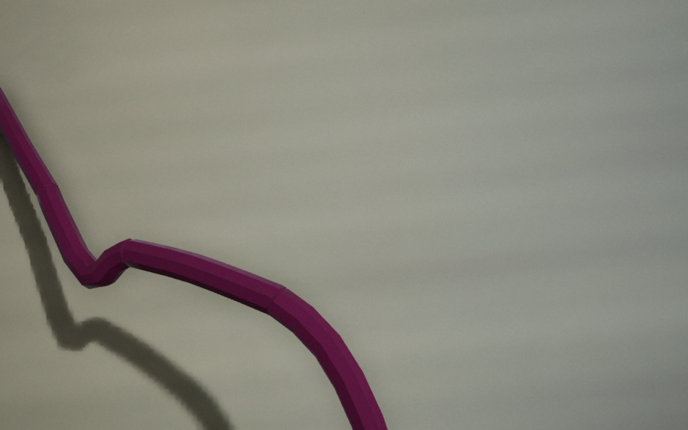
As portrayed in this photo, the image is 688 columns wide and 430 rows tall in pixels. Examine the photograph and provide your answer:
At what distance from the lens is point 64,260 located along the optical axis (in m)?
0.124

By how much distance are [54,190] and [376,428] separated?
2.86 inches

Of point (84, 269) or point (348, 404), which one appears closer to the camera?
point (348, 404)

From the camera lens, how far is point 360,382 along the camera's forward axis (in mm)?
98

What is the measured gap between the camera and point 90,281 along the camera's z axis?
0.120 metres

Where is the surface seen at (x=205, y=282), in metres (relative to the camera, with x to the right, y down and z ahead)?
(-0.020, 0.010, 0.109)

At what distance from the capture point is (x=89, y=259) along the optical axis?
4.82 inches

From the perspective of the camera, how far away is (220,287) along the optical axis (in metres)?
0.107

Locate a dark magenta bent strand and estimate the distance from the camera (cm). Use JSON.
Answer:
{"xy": [292, 308], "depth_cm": 10.2}

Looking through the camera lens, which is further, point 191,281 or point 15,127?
point 15,127

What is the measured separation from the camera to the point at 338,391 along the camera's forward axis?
99mm

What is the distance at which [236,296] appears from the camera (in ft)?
0.349

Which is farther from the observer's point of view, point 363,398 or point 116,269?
point 116,269

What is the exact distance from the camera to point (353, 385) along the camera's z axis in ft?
0.321

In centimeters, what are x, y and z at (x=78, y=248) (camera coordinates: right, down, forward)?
(-4.4, 0.6, 12.4)

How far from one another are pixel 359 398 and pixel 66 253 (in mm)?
58
